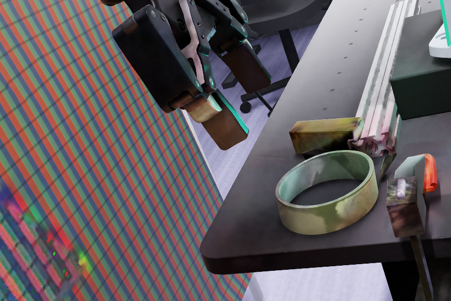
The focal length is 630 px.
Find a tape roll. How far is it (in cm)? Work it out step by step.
Location: (315, 221)
Endpoints: (277, 203), (376, 182)
Span in pixels = √((376 - 277)² + (203 - 182)²) = 101 px
Actual span ≈ 7.9 cm
Depth = focal length · actual span / span in pixels = 630 · 7.9 / 101 = 49.3 cm
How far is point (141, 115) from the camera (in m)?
1.372
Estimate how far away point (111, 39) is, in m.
1.325
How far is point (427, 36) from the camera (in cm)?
65.2
